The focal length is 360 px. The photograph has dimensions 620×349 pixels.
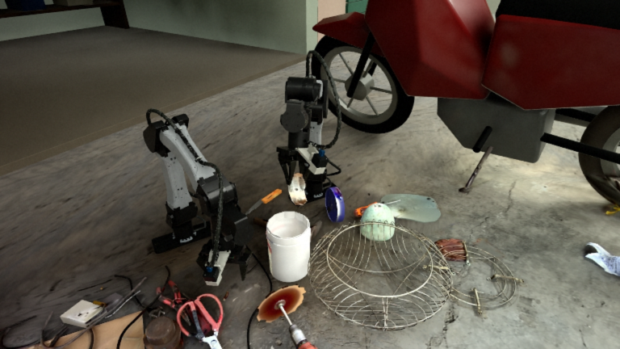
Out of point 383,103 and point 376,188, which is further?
point 383,103

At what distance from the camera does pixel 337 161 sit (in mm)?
1655

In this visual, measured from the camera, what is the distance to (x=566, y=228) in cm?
125.2

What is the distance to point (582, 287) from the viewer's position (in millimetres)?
1031

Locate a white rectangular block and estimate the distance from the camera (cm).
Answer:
(86, 317), 91.9 cm

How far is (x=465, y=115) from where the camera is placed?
1.38 metres

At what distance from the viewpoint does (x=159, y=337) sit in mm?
821

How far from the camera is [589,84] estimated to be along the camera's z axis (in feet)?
3.34

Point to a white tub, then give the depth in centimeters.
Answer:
(296, 254), 99.7 centimeters

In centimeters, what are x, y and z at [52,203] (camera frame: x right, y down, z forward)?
(-98.2, 10.9, 137.9)

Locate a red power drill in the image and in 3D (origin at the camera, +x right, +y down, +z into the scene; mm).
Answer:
(276,301), at (-83, 315, 898)

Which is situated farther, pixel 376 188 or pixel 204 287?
pixel 376 188

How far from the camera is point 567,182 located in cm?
150.0

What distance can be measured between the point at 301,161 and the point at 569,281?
0.85 meters

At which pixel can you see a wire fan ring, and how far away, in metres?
(474, 290), 0.994 metres

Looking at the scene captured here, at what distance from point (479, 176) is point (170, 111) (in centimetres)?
171.8

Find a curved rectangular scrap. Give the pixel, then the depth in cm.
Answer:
(294,191), 98.5 cm

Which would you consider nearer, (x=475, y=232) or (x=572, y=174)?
(x=475, y=232)

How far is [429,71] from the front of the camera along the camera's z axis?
1.26 meters

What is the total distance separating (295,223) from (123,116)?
1422mm

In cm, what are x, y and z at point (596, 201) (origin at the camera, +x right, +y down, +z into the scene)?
(109.3, 10.3, 138.3)

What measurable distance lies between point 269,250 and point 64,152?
51.56 inches
